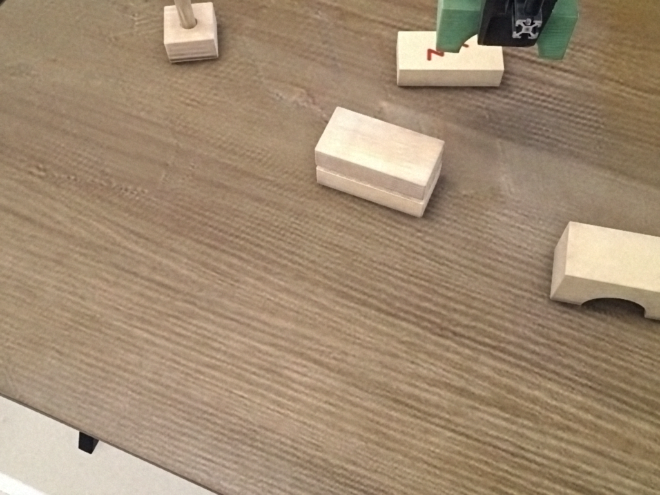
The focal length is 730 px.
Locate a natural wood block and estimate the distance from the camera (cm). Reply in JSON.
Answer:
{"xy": [184, 40], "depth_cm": 42.5}

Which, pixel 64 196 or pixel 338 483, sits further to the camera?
pixel 64 196

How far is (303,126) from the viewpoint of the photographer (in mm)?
418

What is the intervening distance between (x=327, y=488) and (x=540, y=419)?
0.104 m

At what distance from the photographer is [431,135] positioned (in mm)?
414

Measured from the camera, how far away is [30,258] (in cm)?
38.2

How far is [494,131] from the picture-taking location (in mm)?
414

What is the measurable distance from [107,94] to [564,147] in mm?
266

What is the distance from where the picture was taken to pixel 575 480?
0.327m

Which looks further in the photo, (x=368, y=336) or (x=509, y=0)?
(x=368, y=336)

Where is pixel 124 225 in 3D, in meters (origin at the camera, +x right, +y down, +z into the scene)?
(-0.110, -0.012, 0.390)

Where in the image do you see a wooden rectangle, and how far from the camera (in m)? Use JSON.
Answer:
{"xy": [392, 200], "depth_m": 0.384}

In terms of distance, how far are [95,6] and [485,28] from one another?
265mm

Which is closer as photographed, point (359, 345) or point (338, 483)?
point (338, 483)

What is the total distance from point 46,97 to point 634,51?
35.2cm

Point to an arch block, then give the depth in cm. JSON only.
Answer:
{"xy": [633, 263], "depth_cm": 34.2}

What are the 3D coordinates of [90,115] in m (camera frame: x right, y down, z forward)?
(-0.139, -0.077, 0.424)

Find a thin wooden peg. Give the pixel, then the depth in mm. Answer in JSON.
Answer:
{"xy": [187, 19], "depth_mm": 424}

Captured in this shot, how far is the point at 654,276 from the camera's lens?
338 millimetres

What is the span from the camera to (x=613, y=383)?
0.347 metres

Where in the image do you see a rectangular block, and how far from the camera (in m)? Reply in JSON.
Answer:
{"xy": [369, 143], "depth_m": 0.375}

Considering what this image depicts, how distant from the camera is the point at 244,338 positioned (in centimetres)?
36.0
